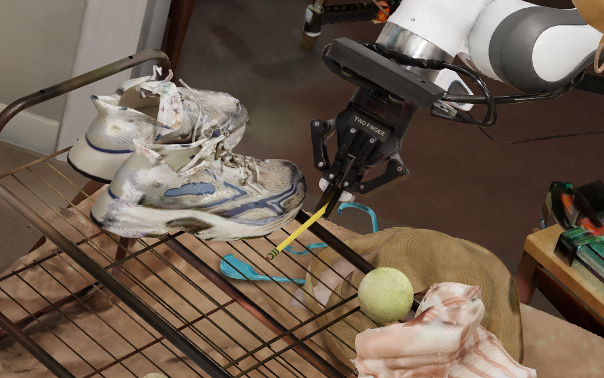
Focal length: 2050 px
**Question:** how about the surface at (602, 290), is it farther than 4 m from the camera
(yes/no)
**Answer:** No

**Question:** Estimate how far from the lens the surface at (433, 96) is. A rough figure will do.
**Answer:** Approx. 2.2 m

**Question:** Depth estimate for the yellow pencil at (296, 233), please. A rough figure will do.
**Answer:** Approx. 2.3 m

**Question:** Who's closer to the camera, the surface at (544, 299) or the sneaker at (249, 191)?
**Answer:** The sneaker at (249, 191)

**Question:** Does the tennis ball at (385, 289) sit beyond the 1 m mark from the camera? (yes/no)
**Answer:** Yes

**Question:** How far off is the shoe rack at (47, 362) from whoever took this picture? A rough figure will do.
**Answer:** Approx. 2.4 m

**Question:** Please tell me the depth of the surface at (223, 147) as seen from the camera. A rough figure will do.
**Answer:** Approx. 2.4 m

